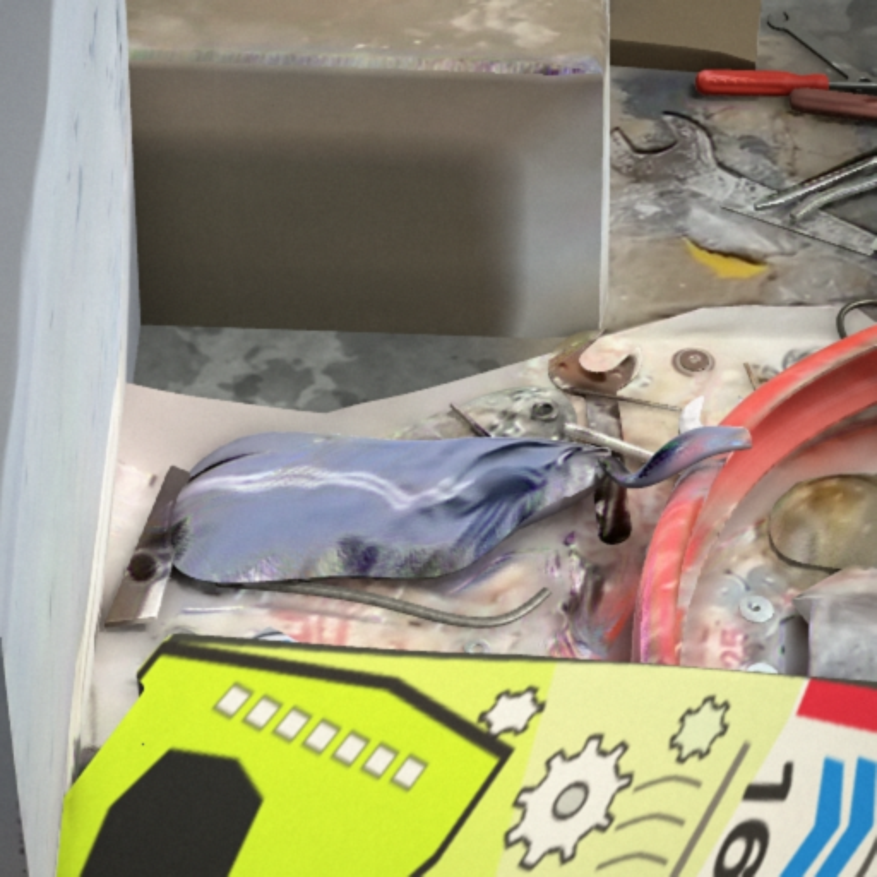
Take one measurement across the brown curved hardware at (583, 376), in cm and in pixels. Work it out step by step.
Actual size ~ 4.8 cm
Edge pixels: (548, 367), (623, 387)
Size in pixels = sqrt((623 - 548)**2 + (387 - 367)**2) = 78 px
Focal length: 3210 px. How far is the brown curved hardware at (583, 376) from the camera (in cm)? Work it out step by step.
Distance = focal length * actual size / size in pixels = 3210 * 4.8 / 78 = 197.5 cm
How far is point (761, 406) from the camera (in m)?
1.857
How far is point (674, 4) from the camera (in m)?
2.196
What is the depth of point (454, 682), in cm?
170.0
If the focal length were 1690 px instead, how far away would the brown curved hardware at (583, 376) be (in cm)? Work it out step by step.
Distance = focal length * actual size / size in pixels = 1690 * 4.8 / 78 = 104.0 cm
